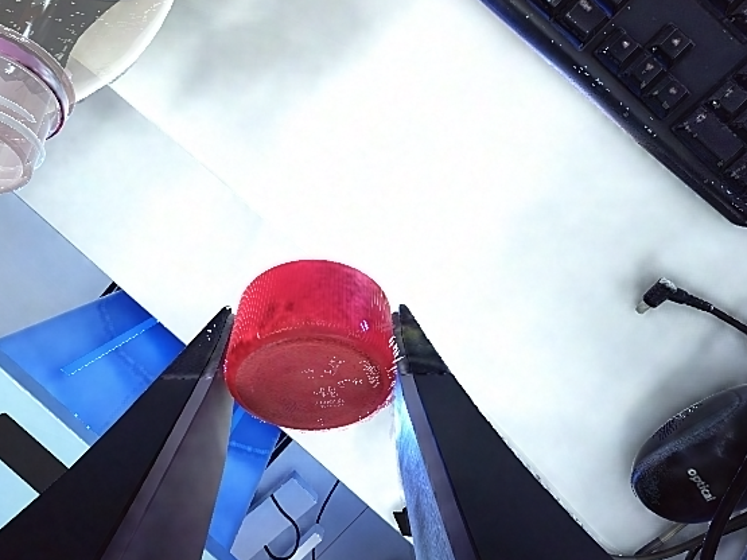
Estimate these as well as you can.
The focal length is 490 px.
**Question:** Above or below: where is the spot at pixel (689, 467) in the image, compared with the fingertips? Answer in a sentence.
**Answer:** In the image, the spot at pixel (689, 467) is below the fingertips.

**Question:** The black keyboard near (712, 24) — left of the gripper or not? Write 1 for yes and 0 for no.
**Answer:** 0

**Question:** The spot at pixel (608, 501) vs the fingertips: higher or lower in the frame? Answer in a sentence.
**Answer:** The spot at pixel (608, 501) is lower in the frame.

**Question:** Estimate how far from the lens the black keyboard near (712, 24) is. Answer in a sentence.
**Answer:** The black keyboard near (712, 24) appears at a camera distance of 272 mm.

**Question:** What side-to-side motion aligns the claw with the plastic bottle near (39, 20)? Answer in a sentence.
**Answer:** Compared with the fingertips, the plastic bottle near (39, 20) sits off to the side by 57 mm left.

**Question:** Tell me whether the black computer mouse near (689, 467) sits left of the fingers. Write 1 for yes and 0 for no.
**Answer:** 0

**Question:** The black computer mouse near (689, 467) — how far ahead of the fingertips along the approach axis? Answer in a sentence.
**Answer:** In the gripper's forward direction, the gap from the tips to the black computer mouse near (689, 467) measures 74 mm.

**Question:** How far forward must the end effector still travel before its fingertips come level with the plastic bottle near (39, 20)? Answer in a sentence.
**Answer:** The remaining forward travel before the fingers are even with the plastic bottle near (39, 20) is 35 mm.

